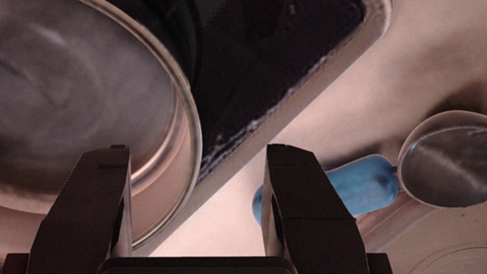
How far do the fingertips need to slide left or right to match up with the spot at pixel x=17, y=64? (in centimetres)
For the spot at pixel x=17, y=64: 5 cm to the left.

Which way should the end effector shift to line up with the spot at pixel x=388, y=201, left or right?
I'd say right.

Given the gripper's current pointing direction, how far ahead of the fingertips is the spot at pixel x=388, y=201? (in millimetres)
Around 30 mm to go.

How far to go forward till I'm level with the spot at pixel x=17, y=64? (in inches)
Approximately 2 in.

